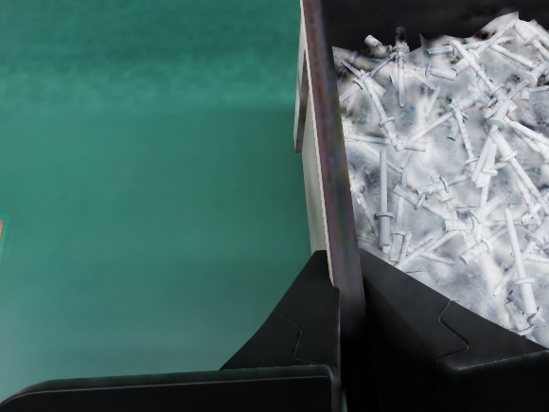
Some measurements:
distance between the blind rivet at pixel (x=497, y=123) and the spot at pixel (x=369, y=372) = 83 mm
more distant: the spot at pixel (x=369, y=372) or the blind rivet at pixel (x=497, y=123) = the blind rivet at pixel (x=497, y=123)
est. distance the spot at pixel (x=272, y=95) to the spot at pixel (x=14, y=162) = 137 mm
